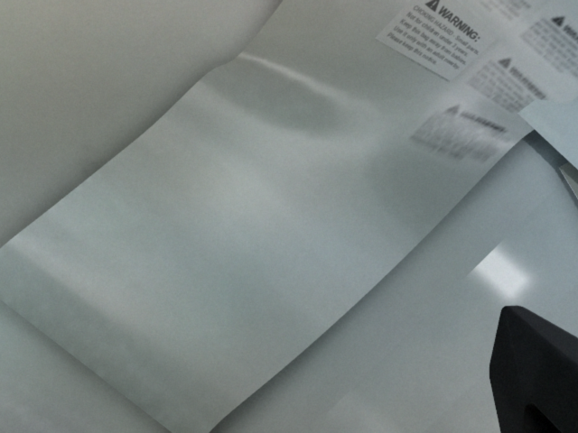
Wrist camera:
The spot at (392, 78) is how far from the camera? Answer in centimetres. I'd say 20.8 cm.
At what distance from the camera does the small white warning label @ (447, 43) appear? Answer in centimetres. 20.4 cm or so.
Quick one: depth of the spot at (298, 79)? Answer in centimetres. Approximately 21.1 cm.
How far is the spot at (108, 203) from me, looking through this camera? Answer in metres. Close to 0.199 m.
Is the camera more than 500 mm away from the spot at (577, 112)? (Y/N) N
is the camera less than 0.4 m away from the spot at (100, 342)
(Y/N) Y
